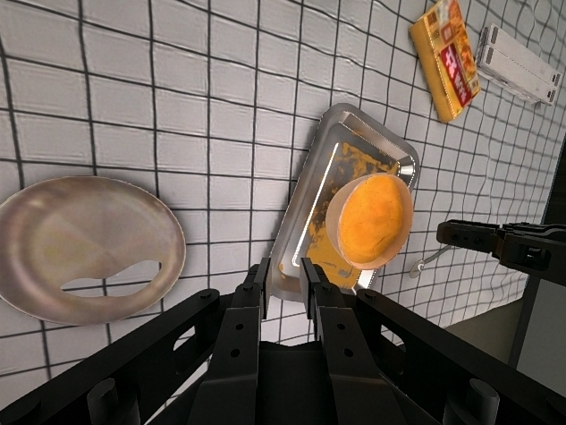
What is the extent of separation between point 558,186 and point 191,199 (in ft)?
4.17

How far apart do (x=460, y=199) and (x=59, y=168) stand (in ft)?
1.90

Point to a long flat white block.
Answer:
(500, 55)

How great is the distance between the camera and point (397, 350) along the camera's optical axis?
75 mm

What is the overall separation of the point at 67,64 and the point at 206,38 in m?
0.12

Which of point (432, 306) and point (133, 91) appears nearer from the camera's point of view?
point (133, 91)

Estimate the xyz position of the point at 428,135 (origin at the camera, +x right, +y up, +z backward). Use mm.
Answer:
(240, 128, -295)

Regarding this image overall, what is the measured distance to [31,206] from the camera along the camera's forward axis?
0.14m

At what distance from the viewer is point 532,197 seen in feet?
1.49

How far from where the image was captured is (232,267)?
0.702 feet

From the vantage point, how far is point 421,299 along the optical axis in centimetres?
36.1

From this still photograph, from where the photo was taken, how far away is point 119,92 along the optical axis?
0.16 metres

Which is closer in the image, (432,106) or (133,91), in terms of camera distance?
(133,91)

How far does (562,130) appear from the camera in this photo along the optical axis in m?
0.45

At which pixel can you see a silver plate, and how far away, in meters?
[58, 245], 0.157 meters

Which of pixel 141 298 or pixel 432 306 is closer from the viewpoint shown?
pixel 141 298

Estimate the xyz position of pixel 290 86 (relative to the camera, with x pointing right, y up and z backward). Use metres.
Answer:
(0.007, 0.145, -0.203)

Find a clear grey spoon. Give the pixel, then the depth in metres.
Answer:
(418, 269), 0.335 metres

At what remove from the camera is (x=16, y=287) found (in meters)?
0.15

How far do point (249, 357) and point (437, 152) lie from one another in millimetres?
408
